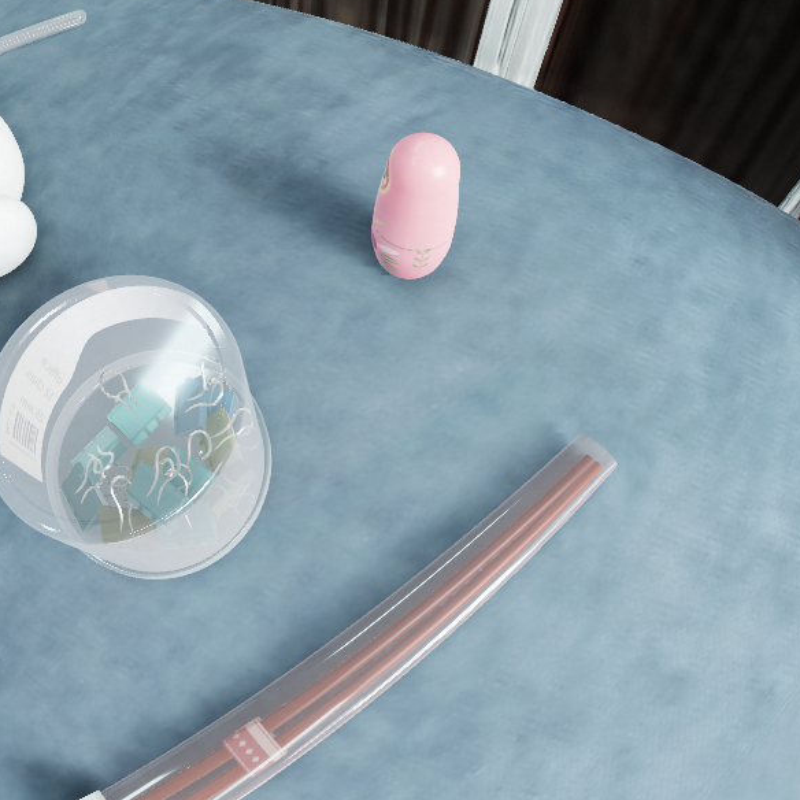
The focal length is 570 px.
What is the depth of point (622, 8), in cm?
40.6
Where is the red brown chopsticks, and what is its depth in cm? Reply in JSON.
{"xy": [211, 756], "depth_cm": 15.4}
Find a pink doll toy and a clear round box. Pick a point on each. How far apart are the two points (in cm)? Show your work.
Pink doll toy: at (400, 267), depth ≈ 26.2 cm
Clear round box: at (95, 384), depth ≈ 16.3 cm
Difference in the image plane ≈ 10.8 cm
Depth difference = 26.2 - 16.3 = 9.9 cm
Straight-line distance = √(difference in the image plane² + depth difference²) = √(10.8² + 9.9²) = 14.7 cm
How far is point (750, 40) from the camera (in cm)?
44.1
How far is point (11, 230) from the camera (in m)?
0.245
